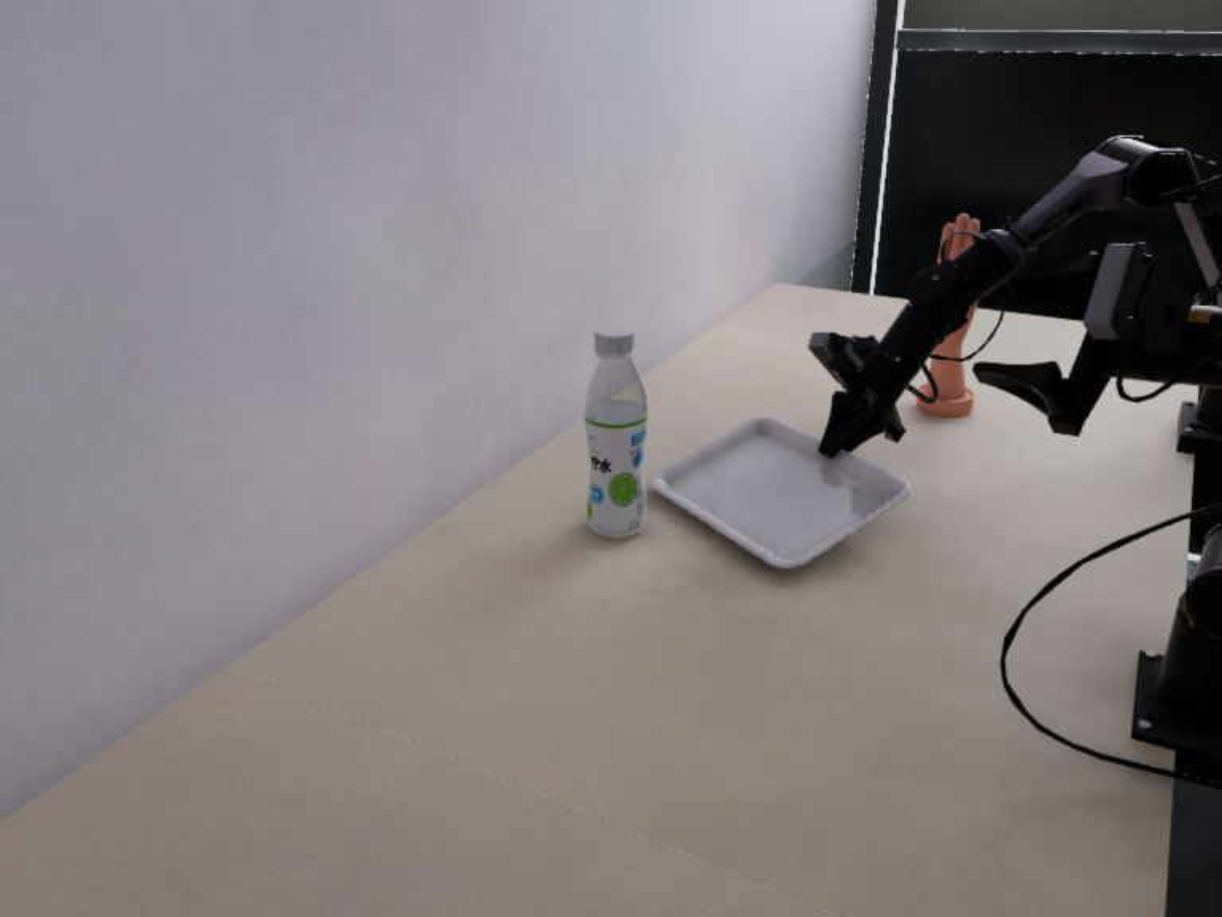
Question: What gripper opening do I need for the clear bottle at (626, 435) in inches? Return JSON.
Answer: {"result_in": 2.4}

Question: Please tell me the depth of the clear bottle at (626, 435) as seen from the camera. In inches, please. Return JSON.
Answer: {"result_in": 41.1}

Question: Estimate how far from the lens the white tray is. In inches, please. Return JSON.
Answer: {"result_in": 43.3}

